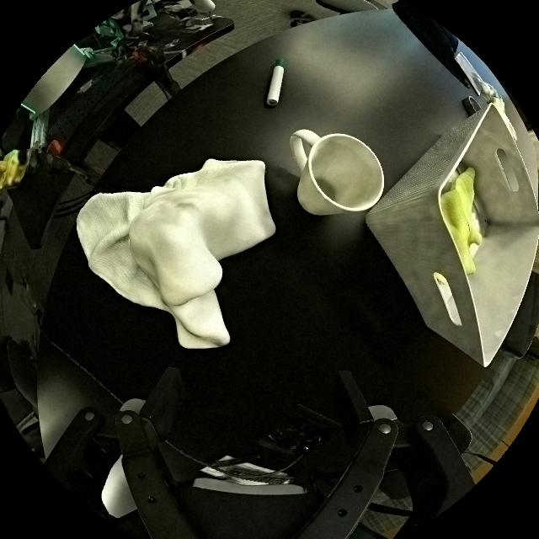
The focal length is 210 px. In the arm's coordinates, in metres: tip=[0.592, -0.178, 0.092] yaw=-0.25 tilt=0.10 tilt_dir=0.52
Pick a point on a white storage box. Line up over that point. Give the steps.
White storage box: pixel (484, 295)
Spot straight below the gripper: (255, 298)
Gap right in the picture ≈ 0.427 m
Gap up in the picture ≈ -0.002 m
Picture right, in the arm's axes = (cos(yaw), sin(yaw)) = (cos(-0.25), sin(-0.25)) = (0.969, -0.247)
Picture up, in the arm's axes = (-sin(yaw), cos(yaw)) = (0.247, 0.969)
Move = gap right × picture right + gap up × picture up = 0.427 × (0.969, -0.247) + (-0.002) × (0.247, 0.969) = (0.413, -0.107) m
New position = tip + move = (0.592, -0.178) + (0.413, -0.107) = (1.005, -0.285) m
Distance to move = √(0.413² + (-0.107)²) = 0.427 m
Lined up before the move (within 0.02 m)? 0.427 ≥ 0.02, so no
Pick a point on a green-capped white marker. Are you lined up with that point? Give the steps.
Green-capped white marker: pixel (275, 82)
Spot straight below the gripper: (255, 298)
Gap right in the picture ≈ 0.029 m
Gap up in the picture ≈ 0.344 m
Picture right, in the arm's axes = (cos(yaw), sin(yaw)) = (cos(-0.25), sin(-0.25)) = (0.969, -0.247)
Picture up, in the arm's axes = (-sin(yaw), cos(yaw)) = (0.247, 0.969)
Move = gap right × picture right + gap up × picture up = 0.029 × (0.969, -0.247) + 0.344 × (0.247, 0.969) = (0.113, 0.326) m
New position = tip + move = (0.592, -0.178) + (0.113, 0.326) = (0.705, 0.148) m
Distance to move = √(0.113² + 0.326²) = 0.345 m
Lined up (within 0.02 m)? 0.345 ≥ 0.02, so no
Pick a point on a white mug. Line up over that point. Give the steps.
White mug: pixel (351, 186)
Spot straight below the gripper: (255, 298)
Gap right in the picture ≈ 0.120 m
Gap up in the picture ≈ 0.151 m
Picture right, in the arm's axes = (cos(yaw), sin(yaw)) = (cos(-0.25), sin(-0.25)) = (0.969, -0.247)
Picture up, in the arm's axes = (-sin(yaw), cos(yaw)) = (0.247, 0.969)
Move = gap right × picture right + gap up × picture up = 0.120 × (0.969, -0.247) + 0.151 × (0.247, 0.969) = (0.154, 0.117) m
New position = tip + move = (0.592, -0.178) + (0.154, 0.117) = (0.746, -0.061) m
Distance to move = √(0.154² + 0.117²) = 0.193 m
Lined up before the move (within 0.02 m)? 0.193 ≥ 0.02, so no
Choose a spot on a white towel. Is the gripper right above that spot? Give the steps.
White towel: pixel (229, 203)
Spot straight below the gripper: (255, 298)
Gap right in the picture ≈ -0.028 m
Gap up in the picture ≈ 0.120 m
Picture right, in the arm's axes = (cos(yaw), sin(yaw)) = (cos(-0.25), sin(-0.25)) = (0.969, -0.247)
Picture up, in the arm's axes = (-sin(yaw), cos(yaw)) = (0.247, 0.969)
Move = gap right × picture right + gap up × picture up = -0.028 × (0.969, -0.247) + 0.120 × (0.247, 0.969) = (0.003, 0.123) m
New position = tip + move = (0.592, -0.178) + (0.003, 0.123) = (0.595, -0.055) m
Distance to move = √(0.003² + 0.123²) = 0.123 m
Lined up (within 0.02 m)? 0.123 ≥ 0.02, so no
